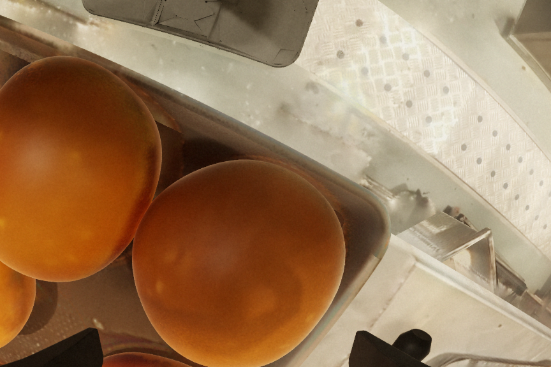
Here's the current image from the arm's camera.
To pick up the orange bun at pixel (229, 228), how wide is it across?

8.8 cm

